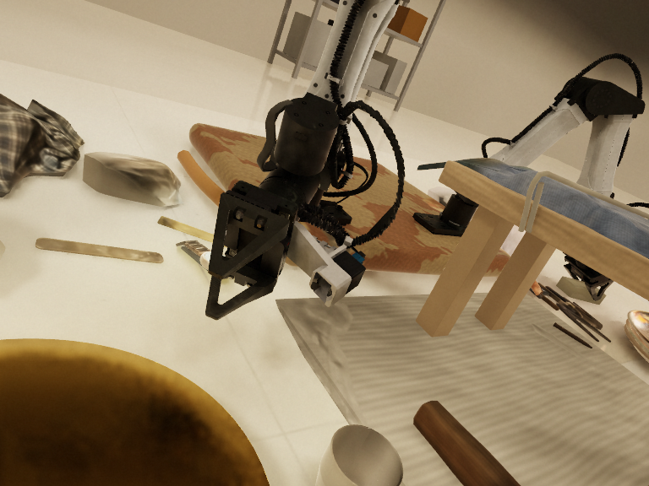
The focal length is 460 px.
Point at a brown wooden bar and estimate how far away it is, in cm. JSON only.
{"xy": [453, 450], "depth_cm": 45.4}
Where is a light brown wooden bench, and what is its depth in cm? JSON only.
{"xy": [558, 233], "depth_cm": 49.4}
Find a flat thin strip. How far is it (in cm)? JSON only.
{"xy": [128, 253], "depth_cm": 59.1}
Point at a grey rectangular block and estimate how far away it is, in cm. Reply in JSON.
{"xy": [576, 288], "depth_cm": 109.6}
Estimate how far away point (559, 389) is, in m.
0.686
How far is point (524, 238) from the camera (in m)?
0.736
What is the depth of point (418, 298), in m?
0.794
